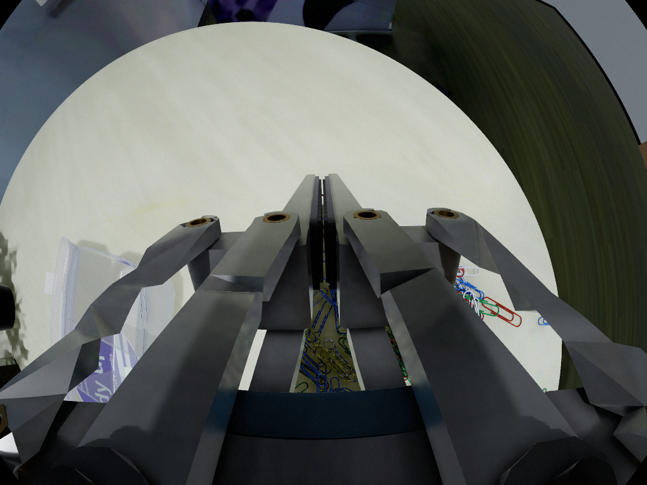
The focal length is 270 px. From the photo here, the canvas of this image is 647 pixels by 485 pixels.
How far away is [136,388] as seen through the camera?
1.6cm

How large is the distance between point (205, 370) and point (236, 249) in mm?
25

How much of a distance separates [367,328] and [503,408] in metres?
0.049

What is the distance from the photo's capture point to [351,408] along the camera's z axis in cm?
2.1

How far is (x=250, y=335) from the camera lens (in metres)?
0.028

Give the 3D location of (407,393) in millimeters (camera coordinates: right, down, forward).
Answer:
(8, 14, 22)

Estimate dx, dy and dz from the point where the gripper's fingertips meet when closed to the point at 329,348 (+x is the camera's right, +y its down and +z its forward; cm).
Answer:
(0.5, 9.8, 4.0)

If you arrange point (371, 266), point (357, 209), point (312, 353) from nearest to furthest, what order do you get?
1. point (371, 266)
2. point (357, 209)
3. point (312, 353)

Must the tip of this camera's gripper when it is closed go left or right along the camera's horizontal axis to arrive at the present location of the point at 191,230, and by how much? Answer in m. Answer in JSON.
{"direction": "left", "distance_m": 0.027}

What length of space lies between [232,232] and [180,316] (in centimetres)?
3.8

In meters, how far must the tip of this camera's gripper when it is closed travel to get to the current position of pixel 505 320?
0.175

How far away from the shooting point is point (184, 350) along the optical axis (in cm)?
2.1

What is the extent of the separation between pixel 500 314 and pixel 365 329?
0.177 m

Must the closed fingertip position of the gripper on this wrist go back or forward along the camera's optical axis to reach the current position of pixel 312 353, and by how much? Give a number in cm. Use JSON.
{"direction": "forward", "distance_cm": 3.6}

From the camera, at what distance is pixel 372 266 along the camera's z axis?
37 mm

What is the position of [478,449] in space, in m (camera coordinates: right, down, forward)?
(0.010, 0.014, 0.012)

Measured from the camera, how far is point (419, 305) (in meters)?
0.027

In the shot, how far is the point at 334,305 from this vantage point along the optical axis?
0.178 metres

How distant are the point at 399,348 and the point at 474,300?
172 millimetres

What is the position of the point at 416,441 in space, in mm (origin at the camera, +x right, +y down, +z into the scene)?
(8, 16, 17)

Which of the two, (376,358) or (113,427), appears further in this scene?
(376,358)

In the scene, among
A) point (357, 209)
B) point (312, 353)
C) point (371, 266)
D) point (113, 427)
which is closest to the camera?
point (113, 427)

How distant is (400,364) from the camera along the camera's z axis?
0.161 meters

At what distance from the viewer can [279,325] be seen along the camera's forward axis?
2.41 inches

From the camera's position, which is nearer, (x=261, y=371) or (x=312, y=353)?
(x=261, y=371)
